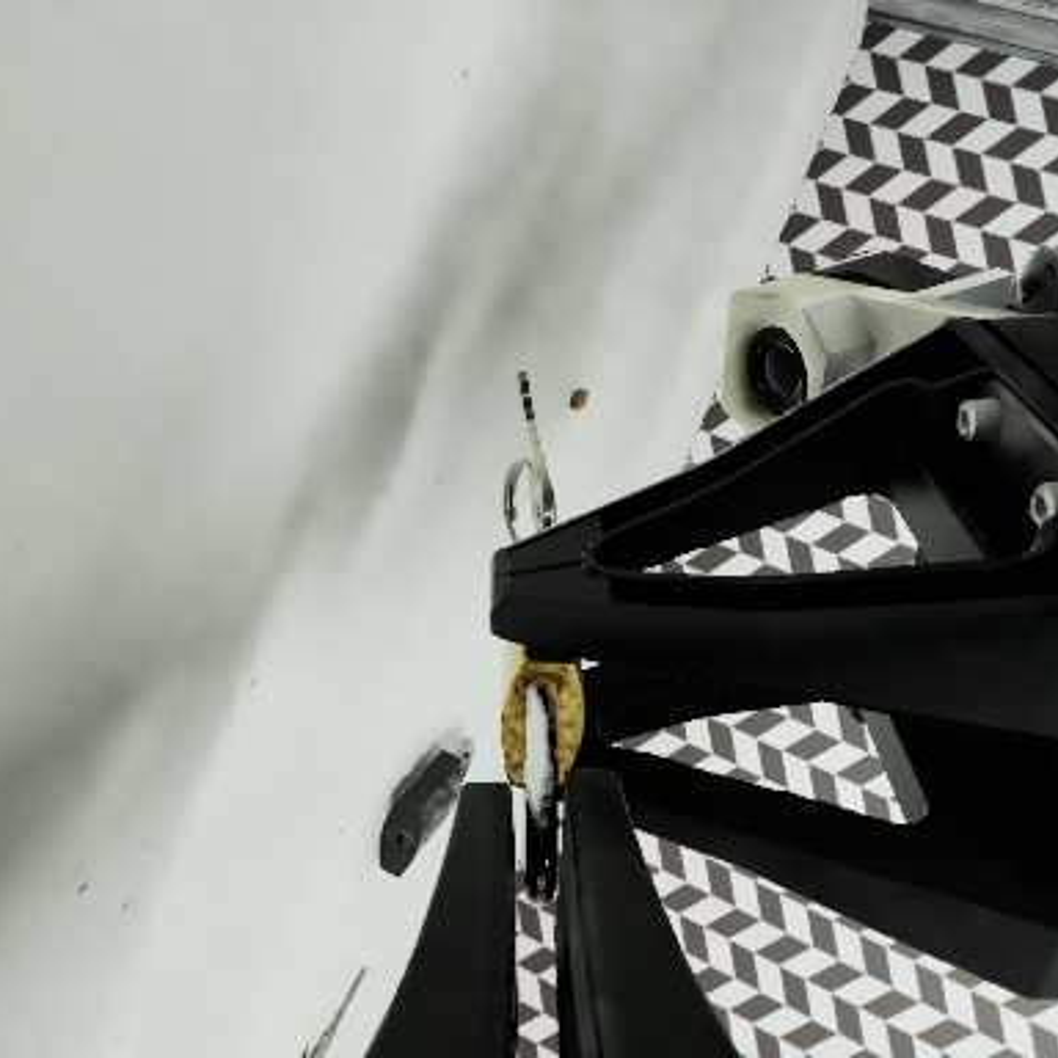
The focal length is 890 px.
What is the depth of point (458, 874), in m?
0.086
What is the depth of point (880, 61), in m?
0.652
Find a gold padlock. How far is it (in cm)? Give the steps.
Position in the image: (527, 690)
Edges: (542, 650), (542, 906)
Span in the image = 906 - 650 = 256 px
True span ≈ 3.0 cm
Distance = focal length * true span / span in the image = 890 * 3.0 / 256 = 10.4 cm
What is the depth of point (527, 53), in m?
0.164
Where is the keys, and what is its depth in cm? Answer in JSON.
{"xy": [541, 480], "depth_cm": 13.8}
